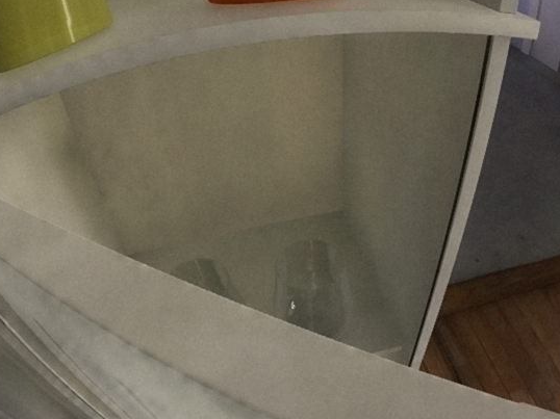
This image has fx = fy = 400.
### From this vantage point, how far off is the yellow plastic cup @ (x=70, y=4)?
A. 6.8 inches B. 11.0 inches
A

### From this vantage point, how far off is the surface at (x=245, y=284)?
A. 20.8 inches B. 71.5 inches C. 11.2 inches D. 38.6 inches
A

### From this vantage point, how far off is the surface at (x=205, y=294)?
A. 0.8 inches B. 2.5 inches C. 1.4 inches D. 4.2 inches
B

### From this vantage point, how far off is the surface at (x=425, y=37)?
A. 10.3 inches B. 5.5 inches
A

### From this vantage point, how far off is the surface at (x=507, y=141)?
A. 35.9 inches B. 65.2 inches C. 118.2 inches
B

